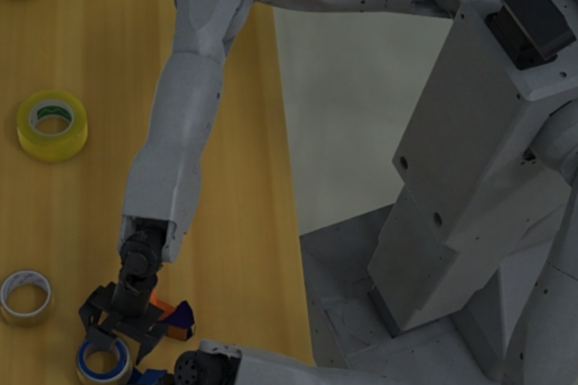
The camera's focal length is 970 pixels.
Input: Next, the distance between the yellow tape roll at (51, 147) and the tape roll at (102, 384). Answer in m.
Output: 0.46
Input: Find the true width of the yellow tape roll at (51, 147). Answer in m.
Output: 0.13
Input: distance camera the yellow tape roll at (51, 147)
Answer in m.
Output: 1.76
